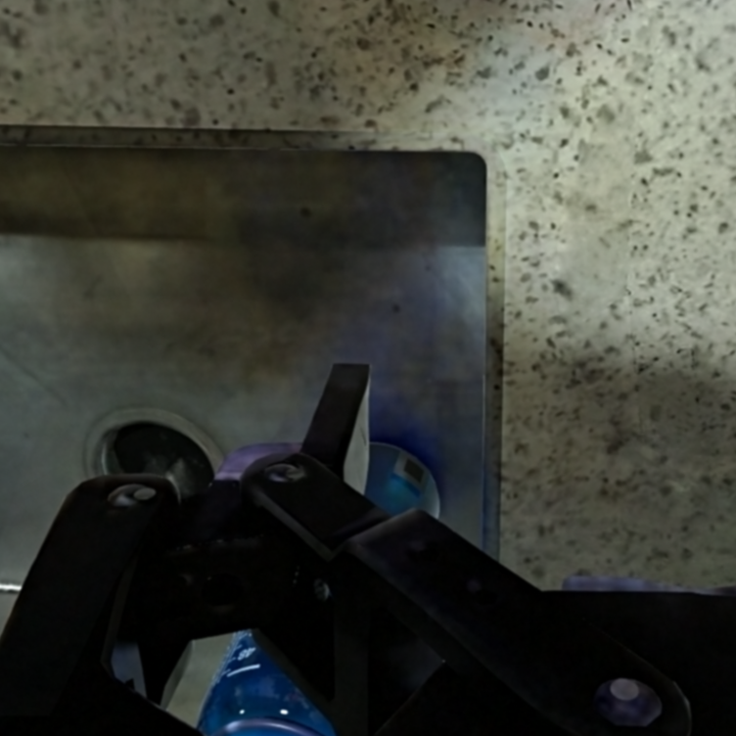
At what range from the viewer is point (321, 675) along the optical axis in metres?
0.114

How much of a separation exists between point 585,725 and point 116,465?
65.6 cm

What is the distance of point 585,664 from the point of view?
0.078 metres

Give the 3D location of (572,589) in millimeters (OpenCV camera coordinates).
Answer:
(24, 26, 99)

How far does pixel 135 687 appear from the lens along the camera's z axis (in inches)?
3.85

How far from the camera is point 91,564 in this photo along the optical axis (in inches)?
3.95

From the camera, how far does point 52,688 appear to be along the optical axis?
8.4 centimetres

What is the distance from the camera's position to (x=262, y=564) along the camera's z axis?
0.383 ft

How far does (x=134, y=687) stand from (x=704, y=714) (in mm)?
60

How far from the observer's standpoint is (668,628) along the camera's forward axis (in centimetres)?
9.1

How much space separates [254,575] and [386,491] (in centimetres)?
43.9

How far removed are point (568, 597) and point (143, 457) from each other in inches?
24.78

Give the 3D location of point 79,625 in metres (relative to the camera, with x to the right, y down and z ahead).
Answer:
(-0.029, 0.026, 0.091)

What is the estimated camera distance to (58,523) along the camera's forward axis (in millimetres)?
108

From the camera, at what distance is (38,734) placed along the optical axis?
79 millimetres

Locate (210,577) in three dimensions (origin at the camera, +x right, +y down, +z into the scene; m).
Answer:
(-0.021, 0.029, 0.120)
